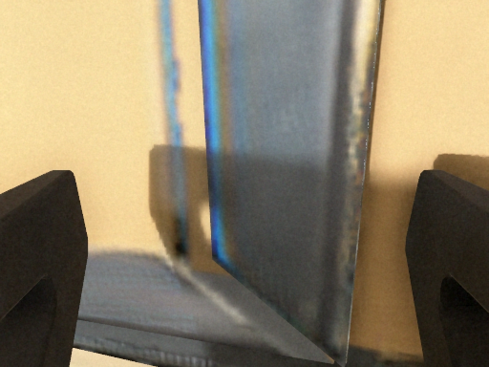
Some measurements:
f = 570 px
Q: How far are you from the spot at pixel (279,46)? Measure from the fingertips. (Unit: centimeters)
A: 2.4
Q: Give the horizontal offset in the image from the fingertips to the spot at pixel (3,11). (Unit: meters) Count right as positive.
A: -0.040
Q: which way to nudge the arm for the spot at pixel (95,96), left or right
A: left
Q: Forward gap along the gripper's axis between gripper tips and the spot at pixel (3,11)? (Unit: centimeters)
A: 2.8
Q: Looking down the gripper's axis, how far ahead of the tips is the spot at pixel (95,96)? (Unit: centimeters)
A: 2.2
